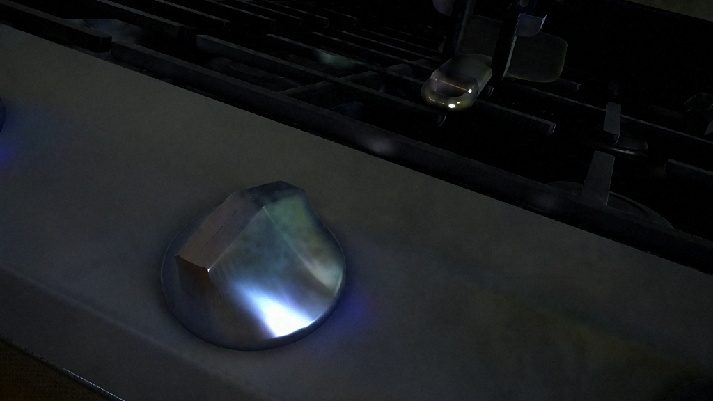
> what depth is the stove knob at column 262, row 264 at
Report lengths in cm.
14.1 centimeters
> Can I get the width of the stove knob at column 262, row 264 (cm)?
4.4 centimeters
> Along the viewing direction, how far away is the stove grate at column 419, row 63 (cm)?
41.7 centimeters
